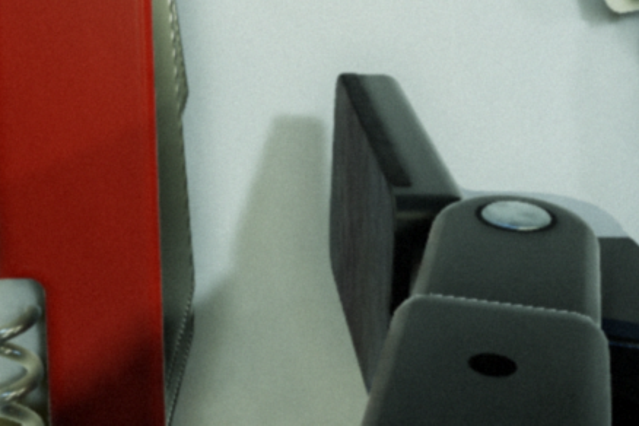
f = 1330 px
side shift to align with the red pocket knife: left: 2 millimetres
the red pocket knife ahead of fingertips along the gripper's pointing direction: 5 millimetres
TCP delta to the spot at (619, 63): right: 61 millimetres; up: 5 millimetres; forward: 24 millimetres
